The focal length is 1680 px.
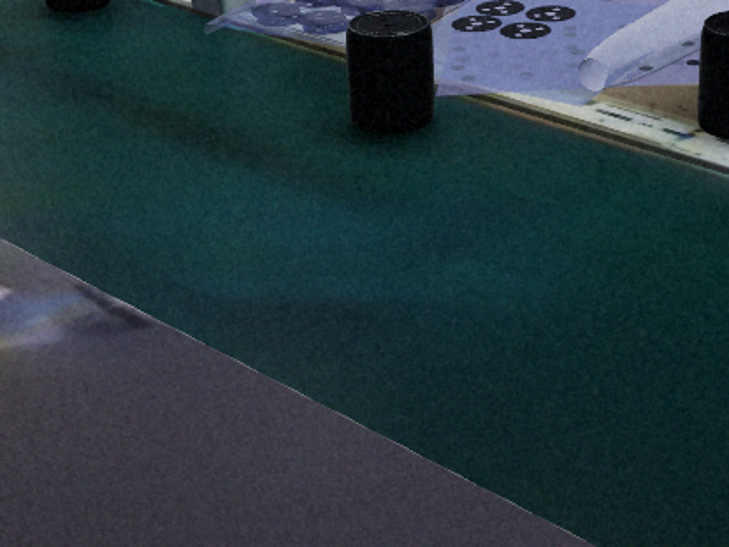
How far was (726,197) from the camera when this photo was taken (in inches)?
48.18

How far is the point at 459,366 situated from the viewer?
1023 mm

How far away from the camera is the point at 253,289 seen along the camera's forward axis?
3.688 feet

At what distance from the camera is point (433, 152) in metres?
1.322

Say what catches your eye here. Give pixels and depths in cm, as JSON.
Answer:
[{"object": "translucent plastic roll", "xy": [620, 58], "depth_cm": 137.5}, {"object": "black cylinder", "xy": [375, 95], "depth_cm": 133.8}, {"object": "black speaker", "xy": [728, 85], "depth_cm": 127.8}]

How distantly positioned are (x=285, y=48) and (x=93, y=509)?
75.0 cm

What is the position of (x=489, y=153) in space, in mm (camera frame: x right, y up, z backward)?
(97, 93, -1314)

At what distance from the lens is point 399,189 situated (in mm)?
1261

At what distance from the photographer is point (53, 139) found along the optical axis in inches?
54.30

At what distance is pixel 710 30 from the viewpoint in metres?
1.277

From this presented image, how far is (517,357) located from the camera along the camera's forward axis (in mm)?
1030

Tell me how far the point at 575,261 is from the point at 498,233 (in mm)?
68

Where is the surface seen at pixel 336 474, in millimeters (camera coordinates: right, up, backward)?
(-16, -108, -913)

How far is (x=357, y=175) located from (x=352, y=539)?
47.6 centimetres
